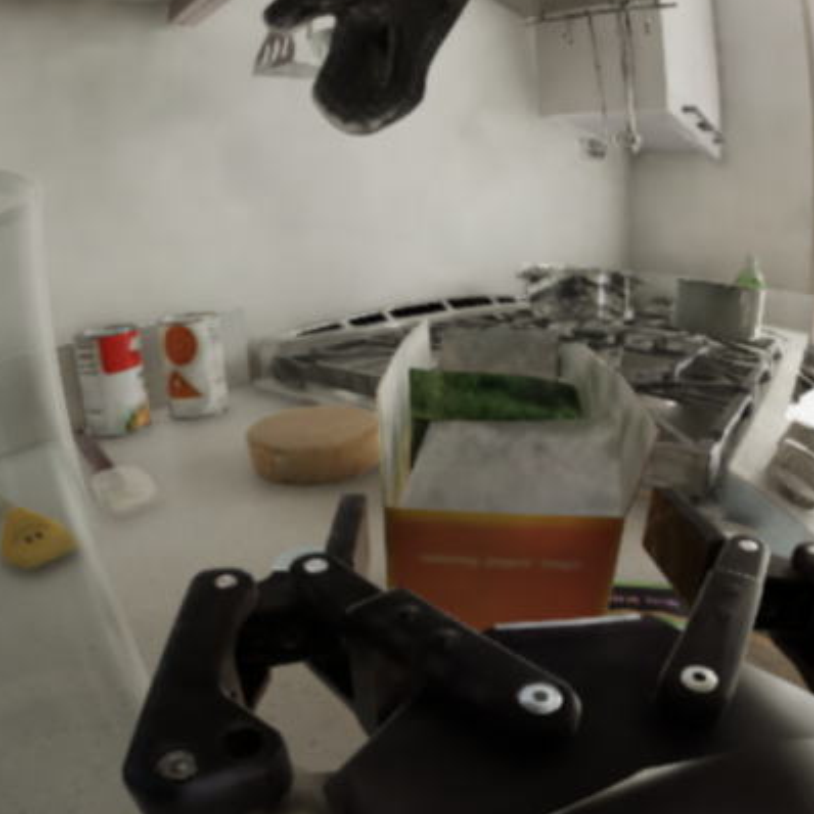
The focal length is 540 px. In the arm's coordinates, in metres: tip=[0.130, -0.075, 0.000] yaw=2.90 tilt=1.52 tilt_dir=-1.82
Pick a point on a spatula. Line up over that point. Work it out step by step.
Spatula: pixel (117, 481)
Going straight down, the gripper lands at: (495, 598)
Gap right in the image ≈ -0.268 m
Gap up in the image ≈ 0.219 m
Image right, in the arm's axes = (cos(yaw), sin(yaw)) = (cos(2.90), sin(2.90)) = (-0.971, 0.239)
Image up, in the arm's axes = (-sin(yaw), cos(yaw)) = (-0.239, -0.971)
Move = gap right · image right + gap up · image up = -0.268 · (-0.971, 0.239) + 0.219 · (-0.239, -0.971) = (0.208, -0.277) m
New position = tip + move = (0.130, -0.075) + (0.208, -0.277) = (0.338, -0.352) m
Length of the move = √(0.208² + (-0.277)²) = 0.346 m
Lined up to begin with (within 0.02 m)? 0.346 ≥ 0.02, so no
